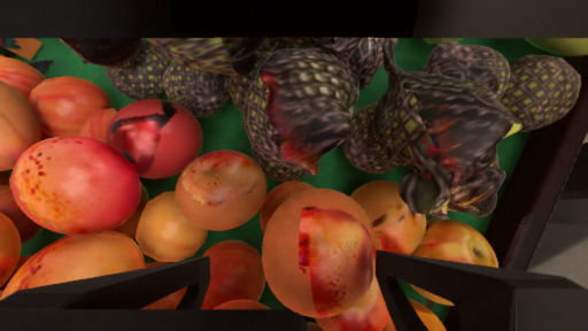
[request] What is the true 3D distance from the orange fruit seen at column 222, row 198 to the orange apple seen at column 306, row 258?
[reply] 0.097 m
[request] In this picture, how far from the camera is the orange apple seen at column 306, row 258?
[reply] 0.124 m
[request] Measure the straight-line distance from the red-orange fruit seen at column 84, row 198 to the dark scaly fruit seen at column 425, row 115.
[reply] 0.226 m
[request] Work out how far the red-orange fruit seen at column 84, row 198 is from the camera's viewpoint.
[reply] 0.160 m
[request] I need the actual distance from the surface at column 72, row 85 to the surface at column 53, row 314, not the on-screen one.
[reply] 0.308 m
